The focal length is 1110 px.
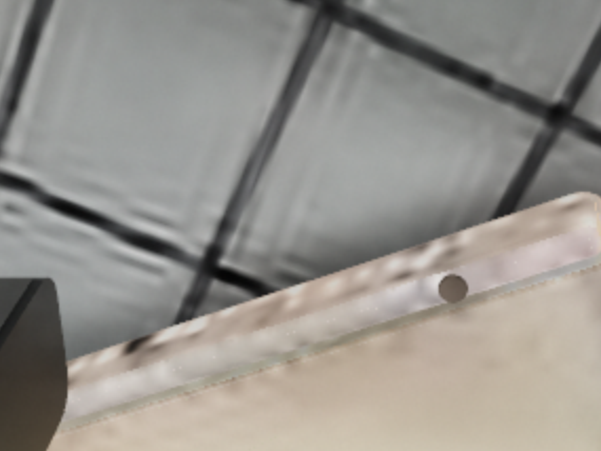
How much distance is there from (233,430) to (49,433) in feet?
0.109

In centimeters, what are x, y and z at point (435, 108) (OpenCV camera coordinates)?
(2.0, -1.8, 16.6)

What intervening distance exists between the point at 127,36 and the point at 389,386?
6.6cm

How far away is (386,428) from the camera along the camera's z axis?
0.583 ft

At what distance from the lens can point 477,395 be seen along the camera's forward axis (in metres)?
0.173

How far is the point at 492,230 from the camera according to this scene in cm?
16.9

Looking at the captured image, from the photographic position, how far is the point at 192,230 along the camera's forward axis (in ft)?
0.588

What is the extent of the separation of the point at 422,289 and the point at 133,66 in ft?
0.178

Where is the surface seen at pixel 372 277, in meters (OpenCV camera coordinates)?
(0.011, 0.008, 0.172)

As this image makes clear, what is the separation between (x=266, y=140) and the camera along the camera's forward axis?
171 mm

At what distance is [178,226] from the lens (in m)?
0.179

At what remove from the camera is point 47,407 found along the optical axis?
0.157 meters

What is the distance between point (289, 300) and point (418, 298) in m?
0.021

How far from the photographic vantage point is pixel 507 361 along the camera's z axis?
17.0 cm

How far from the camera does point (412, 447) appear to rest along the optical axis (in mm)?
179

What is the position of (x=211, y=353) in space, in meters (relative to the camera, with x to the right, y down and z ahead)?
(-0.013, 0.020, 0.175)

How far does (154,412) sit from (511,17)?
0.272 feet
